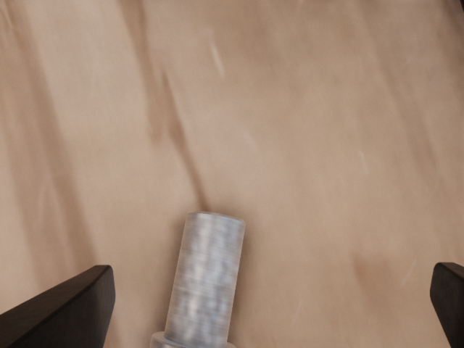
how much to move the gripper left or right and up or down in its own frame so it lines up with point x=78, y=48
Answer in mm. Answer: The alignment correction needed for point x=78, y=48 in the tool frame is 76 millimetres left and 57 millimetres up.
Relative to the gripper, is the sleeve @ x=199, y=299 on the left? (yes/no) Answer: Yes
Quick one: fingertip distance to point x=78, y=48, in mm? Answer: 128 millimetres in a straight line.
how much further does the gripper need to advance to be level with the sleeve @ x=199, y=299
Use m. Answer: Close to 0.024 metres.
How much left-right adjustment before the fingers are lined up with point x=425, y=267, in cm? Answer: It comes to 6.5 centimetres right.
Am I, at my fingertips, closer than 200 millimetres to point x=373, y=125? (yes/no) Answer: Yes
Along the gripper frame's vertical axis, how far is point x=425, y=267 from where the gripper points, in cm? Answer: The TCP, moving up or down in the gripper's frame to center on point x=425, y=267, needs to go 2.5 centimetres down.
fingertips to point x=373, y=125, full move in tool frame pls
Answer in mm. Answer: Shift 46 millimetres right, 28 millimetres up and 76 millimetres forward.
